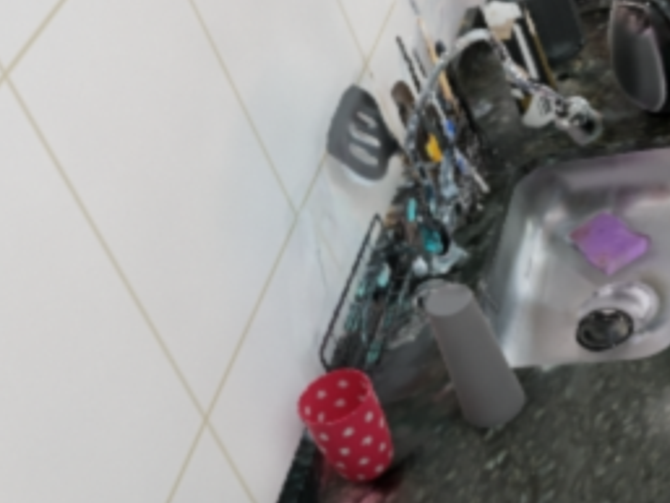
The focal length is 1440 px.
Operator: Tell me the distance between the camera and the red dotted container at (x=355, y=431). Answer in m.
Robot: 1.67
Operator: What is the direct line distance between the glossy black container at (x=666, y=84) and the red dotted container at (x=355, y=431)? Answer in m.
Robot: 0.70
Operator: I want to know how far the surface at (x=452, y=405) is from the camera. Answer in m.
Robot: 1.78
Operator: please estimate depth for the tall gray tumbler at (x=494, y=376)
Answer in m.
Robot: 1.69
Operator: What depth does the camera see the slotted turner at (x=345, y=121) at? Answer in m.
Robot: 1.92
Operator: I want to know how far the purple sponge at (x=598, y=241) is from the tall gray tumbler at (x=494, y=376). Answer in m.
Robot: 0.47
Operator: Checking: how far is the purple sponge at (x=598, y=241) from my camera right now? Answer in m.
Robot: 2.08
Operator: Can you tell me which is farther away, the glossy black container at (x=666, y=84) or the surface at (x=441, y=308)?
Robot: glossy black container at (x=666, y=84)
